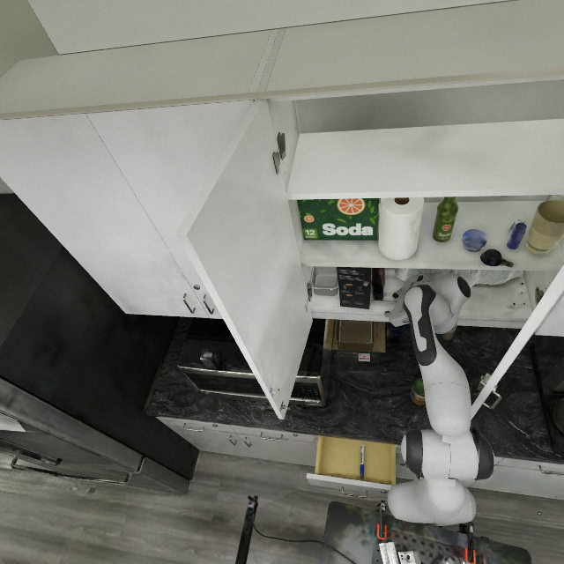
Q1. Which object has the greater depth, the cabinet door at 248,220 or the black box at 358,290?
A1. The black box is the more distant one.

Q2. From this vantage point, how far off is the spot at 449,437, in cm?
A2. Depth: 96 centimetres.

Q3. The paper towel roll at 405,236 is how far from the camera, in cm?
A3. Roughly 112 centimetres from the viewpoint.

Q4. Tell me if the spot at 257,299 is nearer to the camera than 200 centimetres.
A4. Yes.

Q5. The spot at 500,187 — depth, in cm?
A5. About 93 centimetres from the camera.

